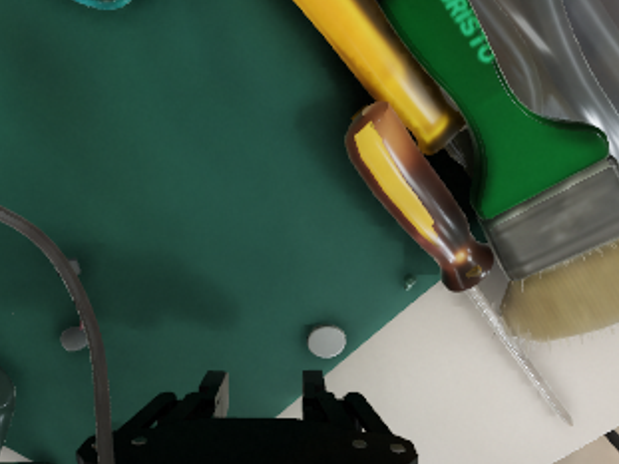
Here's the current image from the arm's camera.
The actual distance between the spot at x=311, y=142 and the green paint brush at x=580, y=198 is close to 11 cm.
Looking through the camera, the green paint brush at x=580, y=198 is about 19 cm away.
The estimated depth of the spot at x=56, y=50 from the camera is 19 cm.
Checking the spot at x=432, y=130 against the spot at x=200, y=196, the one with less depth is the spot at x=432, y=130.
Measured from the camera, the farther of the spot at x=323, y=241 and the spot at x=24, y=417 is the spot at x=24, y=417.
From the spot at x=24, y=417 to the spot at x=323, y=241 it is 21 cm.
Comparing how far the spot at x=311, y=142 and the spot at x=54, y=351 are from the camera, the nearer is the spot at x=311, y=142.
